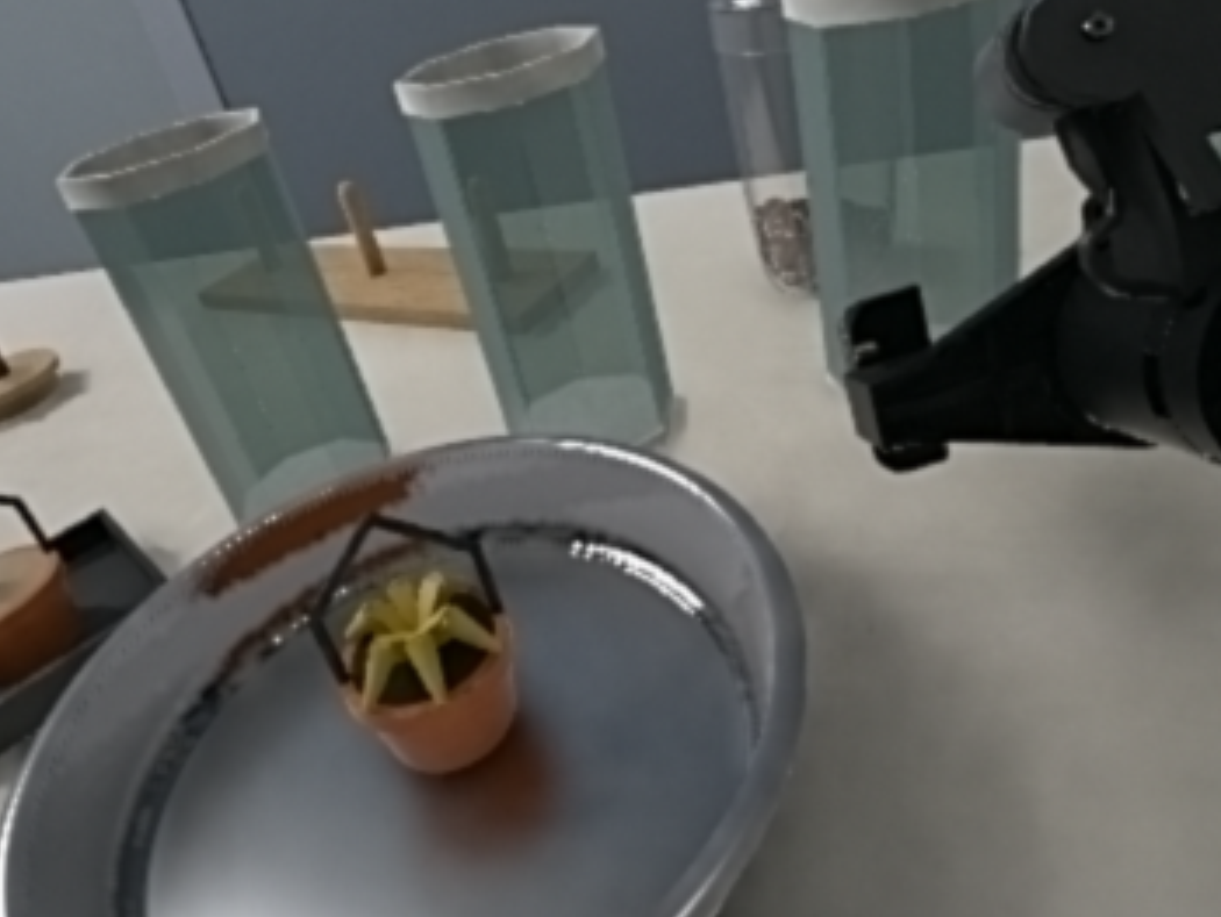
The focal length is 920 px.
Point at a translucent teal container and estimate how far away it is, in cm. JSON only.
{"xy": [298, 385], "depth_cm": 38.7}
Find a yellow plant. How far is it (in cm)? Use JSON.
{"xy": [451, 664], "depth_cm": 28.2}
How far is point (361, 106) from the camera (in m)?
1.26
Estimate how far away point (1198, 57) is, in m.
0.20
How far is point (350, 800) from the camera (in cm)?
29.2
